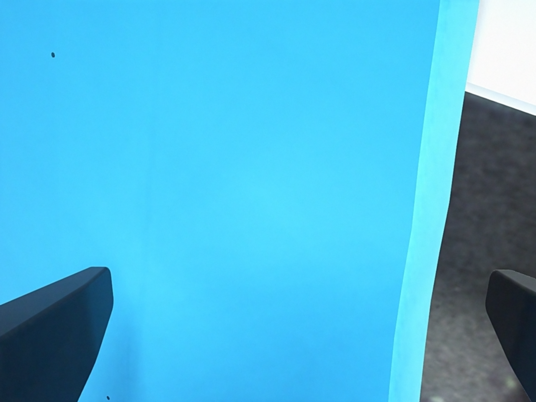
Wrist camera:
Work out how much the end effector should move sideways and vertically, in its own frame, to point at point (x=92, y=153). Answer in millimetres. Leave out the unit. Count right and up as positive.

(-54, 27)

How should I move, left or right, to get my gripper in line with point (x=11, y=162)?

left

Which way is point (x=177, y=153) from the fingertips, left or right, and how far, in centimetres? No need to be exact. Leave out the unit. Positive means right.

-3

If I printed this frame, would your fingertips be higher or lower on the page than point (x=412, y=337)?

Higher

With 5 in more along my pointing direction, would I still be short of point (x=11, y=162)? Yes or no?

No

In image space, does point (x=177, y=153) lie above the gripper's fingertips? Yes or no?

Yes

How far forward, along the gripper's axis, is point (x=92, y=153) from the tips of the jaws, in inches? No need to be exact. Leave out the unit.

1

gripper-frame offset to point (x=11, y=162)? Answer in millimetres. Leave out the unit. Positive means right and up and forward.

(-92, 17, 55)

